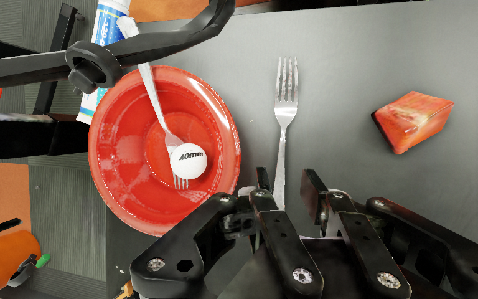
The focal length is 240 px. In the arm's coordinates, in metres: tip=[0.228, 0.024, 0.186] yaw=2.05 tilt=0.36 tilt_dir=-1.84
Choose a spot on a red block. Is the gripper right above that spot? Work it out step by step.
Red block: pixel (393, 125)
Where the gripper would land: (290, 162)
Error right in the image ~ 0.087 m
Error up in the image ~ 0.042 m
Image right, in the arm's axes = (cos(yaw), sin(yaw)) = (cos(2.05), sin(2.05)) = (-0.461, 0.887)
Image up, in the arm's axes = (-sin(yaw), cos(yaw)) = (-0.887, -0.461)
Move = error right * image right + error up * image up = 0.087 * (-0.461, 0.887) + 0.042 * (-0.887, -0.461) = (-0.077, 0.058) m
New position = tip + move = (0.228, 0.024) + (-0.077, 0.058) = (0.151, 0.082) m
Distance to move = sqrt((-0.077)**2 + 0.058**2) = 0.096 m
Lined up (within 0.02 m)? 0.096 >= 0.02, so no
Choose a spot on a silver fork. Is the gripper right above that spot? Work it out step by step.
Silver fork: pixel (177, 141)
Where the gripper would land: (290, 162)
Error right in the image ~ -0.129 m
Error up in the image ~ 0.019 m
Image right, in the arm's axes = (cos(yaw), sin(yaw)) = (cos(2.05), sin(2.05)) = (-0.461, 0.887)
Image up, in the arm's axes = (-sin(yaw), cos(yaw)) = (-0.887, -0.461)
Move = error right * image right + error up * image up = -0.129 * (-0.461, 0.887) + 0.019 * (-0.887, -0.461) = (0.043, -0.123) m
New position = tip + move = (0.228, 0.024) + (0.043, -0.123) = (0.271, -0.099) m
Distance to move = sqrt(0.043**2 + (-0.123)**2) = 0.130 m
Lined up (within 0.02 m)? 0.130 >= 0.02, so no
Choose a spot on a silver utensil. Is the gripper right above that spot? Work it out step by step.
Silver utensil: pixel (282, 112)
Where the gripper would land: (290, 162)
Error right in the image ~ -0.012 m
Error up in the image ~ 0.056 m
Image right, in the arm's axes = (cos(yaw), sin(yaw)) = (cos(2.05), sin(2.05)) = (-0.461, 0.887)
Image up, in the arm's axes = (-sin(yaw), cos(yaw)) = (-0.887, -0.461)
Move = error right * image right + error up * image up = -0.012 * (-0.461, 0.887) + 0.056 * (-0.887, -0.461) = (-0.044, -0.036) m
New position = tip + move = (0.228, 0.024) + (-0.044, -0.036) = (0.184, -0.012) m
Distance to move = sqrt((-0.044)**2 + (-0.036)**2) = 0.057 m
Lined up (within 0.02 m)? 0.057 >= 0.02, so no
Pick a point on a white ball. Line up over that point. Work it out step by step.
White ball: pixel (185, 162)
Where the gripper would land: (290, 162)
Error right in the image ~ -0.104 m
Error up in the image ~ 0.000 m
Image right, in the arm's axes = (cos(yaw), sin(yaw)) = (cos(2.05), sin(2.05)) = (-0.461, 0.887)
Image up, in the arm's axes = (-sin(yaw), cos(yaw)) = (-0.887, -0.461)
Move = error right * image right + error up * image up = -0.104 * (-0.461, 0.887) + 0.000 * (-0.887, -0.461) = (0.048, -0.092) m
New position = tip + move = (0.228, 0.024) + (0.048, -0.092) = (0.276, -0.068) m
Distance to move = sqrt(0.048**2 + (-0.092)**2) = 0.104 m
Lined up to begin with (within 0.02 m)? 0.104 >= 0.02, so no
